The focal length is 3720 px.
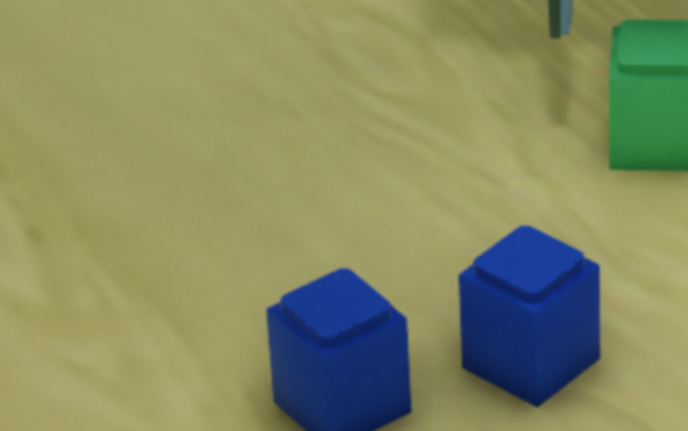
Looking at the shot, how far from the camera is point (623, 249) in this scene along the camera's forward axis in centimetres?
124.9

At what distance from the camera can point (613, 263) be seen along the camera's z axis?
4.079 feet

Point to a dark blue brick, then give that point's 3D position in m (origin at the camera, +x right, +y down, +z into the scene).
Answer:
(357, 335), at (0.004, 0.037, 1.157)

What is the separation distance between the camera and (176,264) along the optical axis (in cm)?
125.4

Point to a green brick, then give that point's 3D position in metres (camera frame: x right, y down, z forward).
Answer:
[642,48], at (0.102, -0.057, 1.267)

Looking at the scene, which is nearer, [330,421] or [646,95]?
[330,421]

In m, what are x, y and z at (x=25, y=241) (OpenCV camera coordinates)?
(-0.109, 0.009, 1.269)

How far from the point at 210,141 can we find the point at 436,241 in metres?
0.101

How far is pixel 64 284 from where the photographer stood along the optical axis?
1.249m

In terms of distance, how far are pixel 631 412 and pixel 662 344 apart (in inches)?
1.39

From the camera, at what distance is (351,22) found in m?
1.366

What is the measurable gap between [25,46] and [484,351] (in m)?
0.259

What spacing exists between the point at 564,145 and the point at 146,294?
0.162m

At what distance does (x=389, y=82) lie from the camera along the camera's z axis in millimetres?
1334

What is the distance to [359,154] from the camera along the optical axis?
51.16 inches

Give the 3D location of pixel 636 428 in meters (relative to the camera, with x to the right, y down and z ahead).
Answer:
(0.093, 0.067, 1.175)

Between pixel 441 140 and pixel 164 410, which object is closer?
pixel 164 410

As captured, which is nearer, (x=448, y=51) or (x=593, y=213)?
(x=593, y=213)

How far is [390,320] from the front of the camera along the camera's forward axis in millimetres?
1163
